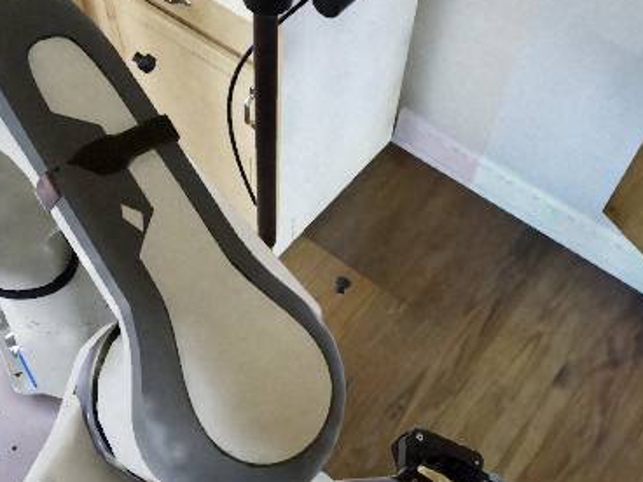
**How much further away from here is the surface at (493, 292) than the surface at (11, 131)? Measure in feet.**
about 6.0 ft

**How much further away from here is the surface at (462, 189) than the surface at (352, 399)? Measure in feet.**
about 1.2 ft

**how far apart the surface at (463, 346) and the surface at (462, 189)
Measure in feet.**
about 1.6 ft

